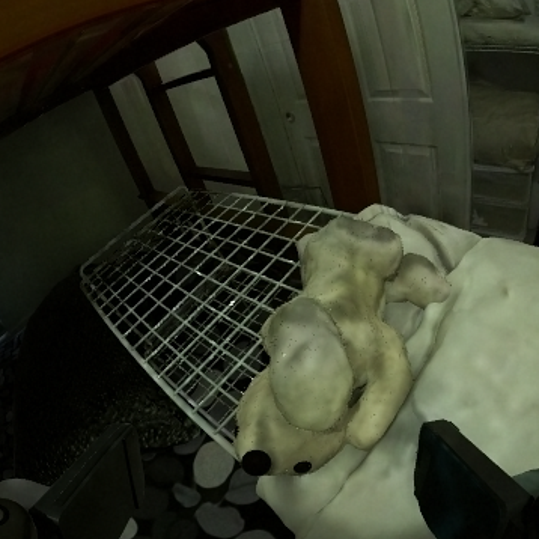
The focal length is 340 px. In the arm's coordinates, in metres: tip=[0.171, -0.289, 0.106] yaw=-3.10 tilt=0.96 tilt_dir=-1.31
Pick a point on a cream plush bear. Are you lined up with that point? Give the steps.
Cream plush bear: at (347, 325)
Where the gripper would land if lowered vertically: (334, 510)
Gap right in the picture ~ 0.024 m
Gap up in the picture ~ 0.092 m
Picture right, in the arm's axes = (cos(yaw), sin(yaw)) = (cos(-3.10), sin(-3.10)) = (-0.999, -0.042)
Picture up, in the arm's axes = (-sin(yaw), cos(yaw)) = (0.042, -0.999)
Move = gap right * picture right + gap up * picture up = 0.024 * (-0.999, -0.042) + 0.092 * (0.042, -0.999) = (-0.020, -0.093) m
New position = tip + move = (0.171, -0.289) + (-0.020, -0.093) = (0.151, -0.382) m
Distance to move = sqrt((-0.020)**2 + (-0.093)**2) = 0.095 m
Lined up (within 0.02 m)? 0.095 >= 0.02, so no
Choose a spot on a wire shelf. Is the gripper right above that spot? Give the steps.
Wire shelf: at (204, 426)
Where the gripper would land if lowered vertically: (334, 510)
Gap right in the picture ~ -0.089 m
Gap up in the picture ~ 0.071 m
Picture right, in the arm's axes = (cos(yaw), sin(yaw)) = (cos(-3.10), sin(-3.10)) = (-0.999, -0.042)
Picture up, in the arm's axes = (-sin(yaw), cos(yaw)) = (0.042, -0.999)
Move = gap right * picture right + gap up * picture up = -0.089 * (-0.999, -0.042) + 0.071 * (0.042, -0.999) = (0.092, -0.067) m
New position = tip + move = (0.171, -0.289) + (0.092, -0.067) = (0.263, -0.356) m
Distance to move = sqrt(0.092**2 + (-0.067)**2) = 0.114 m
Lined up (within 0.02 m)? 0.114 >= 0.02, so no
